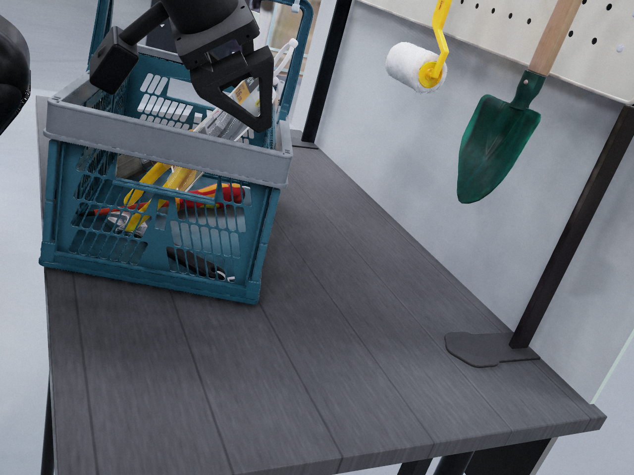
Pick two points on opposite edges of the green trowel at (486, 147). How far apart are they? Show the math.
Actual size ~ 11.8 cm
Edges: (457, 197), (532, 72)
Size in the image = sqrt((532 - 457)**2 + (197 - 72)**2) = 146 px
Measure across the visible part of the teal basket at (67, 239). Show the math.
Actual size ~ 19.6 cm
Edges: (46, 118), (293, 154)
Size in the image = sqrt((293 - 46)**2 + (154 - 118)**2) = 250 px
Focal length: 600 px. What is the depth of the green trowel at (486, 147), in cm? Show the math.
Distance = focal length * actual size / size in the image = 600 * 11.8 / 146 = 48.5 cm
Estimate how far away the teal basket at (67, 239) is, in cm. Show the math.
Distance = focal length * actual size / size in the image = 600 * 19.6 / 250 = 47.0 cm
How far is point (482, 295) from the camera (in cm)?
68.9
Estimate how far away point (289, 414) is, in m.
0.44
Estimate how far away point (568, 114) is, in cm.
59.1
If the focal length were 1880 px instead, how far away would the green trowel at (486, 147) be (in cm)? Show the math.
Distance = focal length * actual size / size in the image = 1880 * 11.8 / 146 = 151.9 cm
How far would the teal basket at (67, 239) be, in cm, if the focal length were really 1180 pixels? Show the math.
Distance = focal length * actual size / size in the image = 1180 * 19.6 / 250 = 92.5 cm
